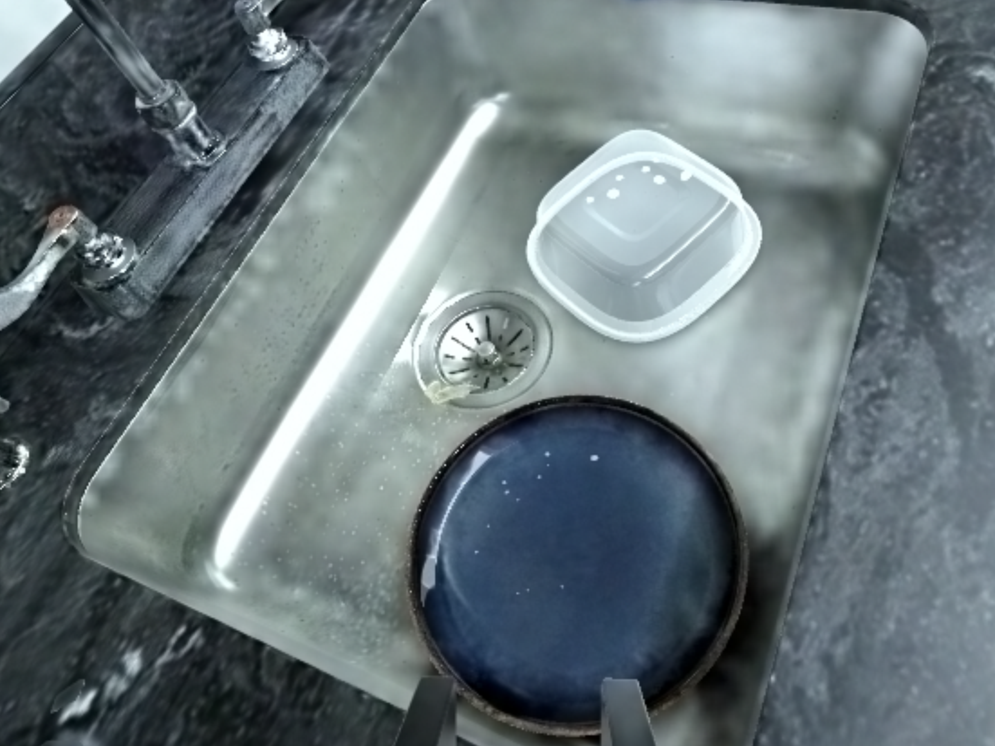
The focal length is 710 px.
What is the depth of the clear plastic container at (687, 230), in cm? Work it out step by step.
Actual size ~ 16.1 cm
Edge pixels: (569, 311), (713, 166)
Apparent size = sqrt((713 - 569)**2 + (311 - 166)**2) = 204 px
Depth = focal length * actual size / apparent size = 710 * 16.1 / 204 = 56.0 cm
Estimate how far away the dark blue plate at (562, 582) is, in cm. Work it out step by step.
Actual size ~ 22.5 cm
Edge pixels: (411, 619), (740, 509)
Apparent size = sqrt((740 - 411)**2 + (619 - 509)**2) = 347 px
Depth = focal length * actual size / apparent size = 710 * 22.5 / 347 = 46.0 cm
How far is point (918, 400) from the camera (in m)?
0.347
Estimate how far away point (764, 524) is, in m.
0.472
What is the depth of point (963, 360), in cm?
35.2
